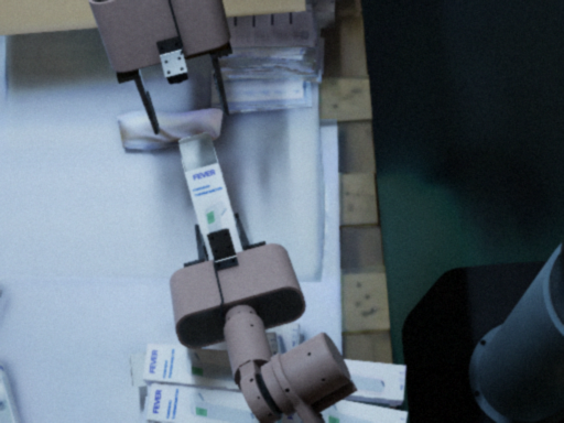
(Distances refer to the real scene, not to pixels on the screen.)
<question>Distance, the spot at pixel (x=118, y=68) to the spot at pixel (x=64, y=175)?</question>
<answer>My estimate is 0.32 m.</answer>
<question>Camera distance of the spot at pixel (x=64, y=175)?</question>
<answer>Estimated at 1.72 m.</answer>
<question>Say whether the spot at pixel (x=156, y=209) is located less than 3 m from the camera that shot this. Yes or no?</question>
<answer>Yes</answer>
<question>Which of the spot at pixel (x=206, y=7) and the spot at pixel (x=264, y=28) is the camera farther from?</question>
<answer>the spot at pixel (x=264, y=28)</answer>
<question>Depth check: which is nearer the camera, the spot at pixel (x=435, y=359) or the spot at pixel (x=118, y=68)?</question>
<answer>Looks like the spot at pixel (x=118, y=68).</answer>
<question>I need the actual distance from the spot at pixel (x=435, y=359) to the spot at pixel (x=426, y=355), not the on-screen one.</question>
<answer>Roughly 0.02 m.</answer>
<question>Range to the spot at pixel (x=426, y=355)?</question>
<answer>Roughly 2.33 m from the viewpoint.</answer>
